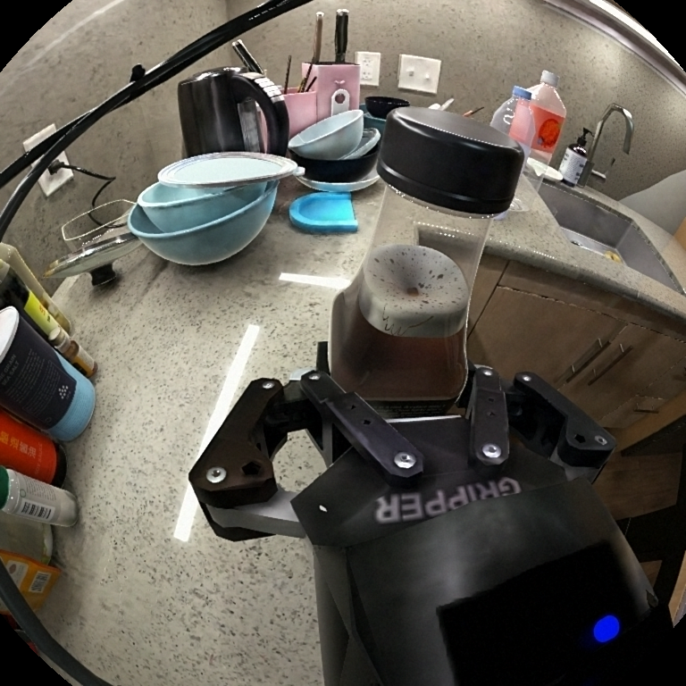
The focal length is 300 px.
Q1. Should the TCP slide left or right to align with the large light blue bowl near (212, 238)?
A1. Pretty sure it's left.

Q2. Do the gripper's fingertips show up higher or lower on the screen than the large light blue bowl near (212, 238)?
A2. The gripper's fingertips are lower in the image.

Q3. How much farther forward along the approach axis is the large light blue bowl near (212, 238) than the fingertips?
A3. Around 17.1 centimetres to go.

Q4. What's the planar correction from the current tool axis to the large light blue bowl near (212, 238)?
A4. Move 16.1 centimetres to the left and 6.2 centimetres up.

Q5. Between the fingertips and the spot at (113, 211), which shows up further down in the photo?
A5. The fingertips are further down in the photo.

